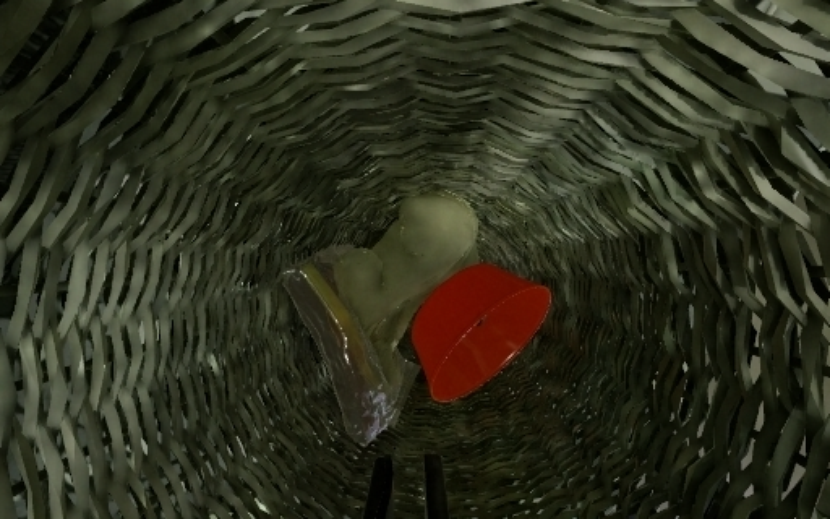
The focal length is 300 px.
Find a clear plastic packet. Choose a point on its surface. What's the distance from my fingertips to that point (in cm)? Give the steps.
Where the fingertips would meet: at (408, 481), depth ~ 10.5 cm
Clear plastic packet: at (357, 390), depth ~ 20.4 cm
Ahead = object depth - fingertip depth = 20.4 - 10.5 = 9.9 cm
Right of the fingertips ~ -3.8 cm
Down from the fingertips ~ 1.1 cm
Total distance = sqrt(ahead**2 + right**2 + down**2) = sqrt(9.9**2 + (-3.8)**2 + 1.1**2) = 10.7 cm
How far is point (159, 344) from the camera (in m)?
0.132
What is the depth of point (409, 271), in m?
0.200
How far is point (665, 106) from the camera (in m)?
0.084
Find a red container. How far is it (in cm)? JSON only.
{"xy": [517, 317], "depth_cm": 26.9}
